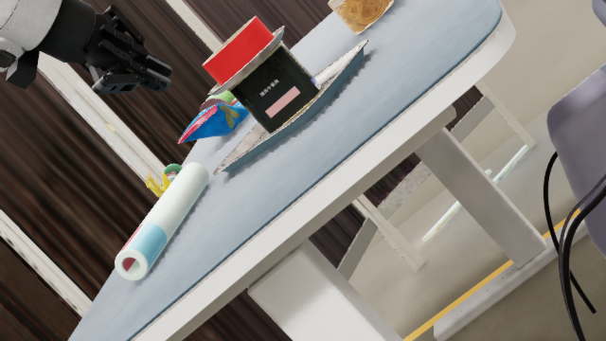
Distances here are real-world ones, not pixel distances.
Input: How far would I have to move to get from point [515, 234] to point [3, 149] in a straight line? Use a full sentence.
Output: Point [515, 234] and point [3, 149] are 1.13 m apart.
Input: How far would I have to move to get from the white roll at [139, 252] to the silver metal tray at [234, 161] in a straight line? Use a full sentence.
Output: The white roll at [139, 252] and the silver metal tray at [234, 161] are 0.20 m apart.
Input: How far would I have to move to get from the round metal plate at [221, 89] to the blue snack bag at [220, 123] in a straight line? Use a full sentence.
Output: The round metal plate at [221, 89] and the blue snack bag at [220, 123] are 0.47 m apart.
